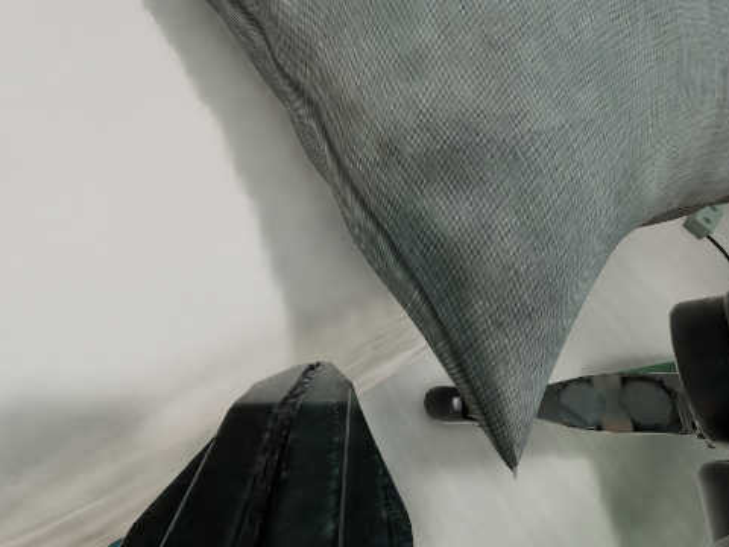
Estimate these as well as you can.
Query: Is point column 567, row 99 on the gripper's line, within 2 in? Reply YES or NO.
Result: NO
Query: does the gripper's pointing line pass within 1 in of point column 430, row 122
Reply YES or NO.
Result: NO
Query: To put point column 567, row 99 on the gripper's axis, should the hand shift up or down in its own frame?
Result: up
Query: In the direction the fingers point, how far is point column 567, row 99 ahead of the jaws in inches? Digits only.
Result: 0.4
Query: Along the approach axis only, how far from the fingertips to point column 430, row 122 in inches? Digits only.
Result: 0.4
